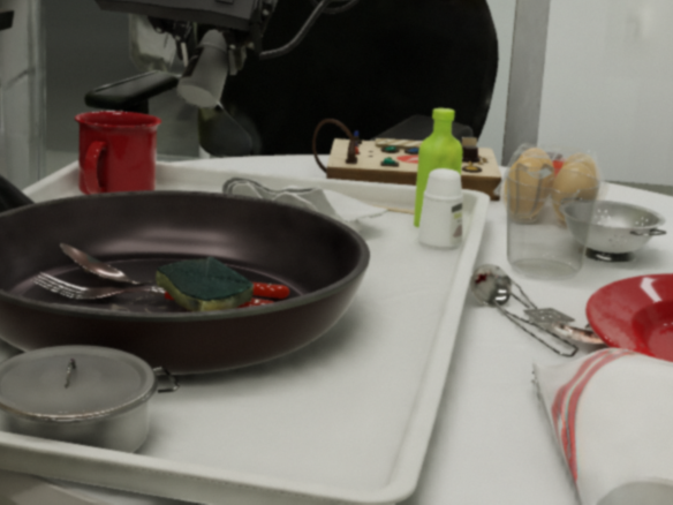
Judging from the image, the white shaker at 448,205 is about 7.6 cm long.
To grasp the white shaker at 448,205, the gripper must open about 3.7 cm.
The real width of the clear cup at 559,246 is roughly 7.3 cm.
